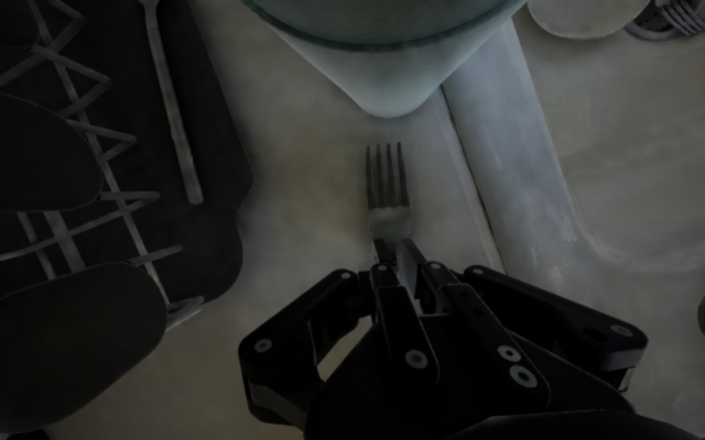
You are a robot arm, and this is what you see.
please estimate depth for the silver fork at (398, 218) Approximately 0.168 metres.
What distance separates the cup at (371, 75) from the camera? Approximately 0.067 metres.
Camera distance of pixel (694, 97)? Approximately 0.296 metres.
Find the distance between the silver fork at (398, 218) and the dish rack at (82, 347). Approximately 0.150 metres.
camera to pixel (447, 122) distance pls Approximately 0.168 metres.
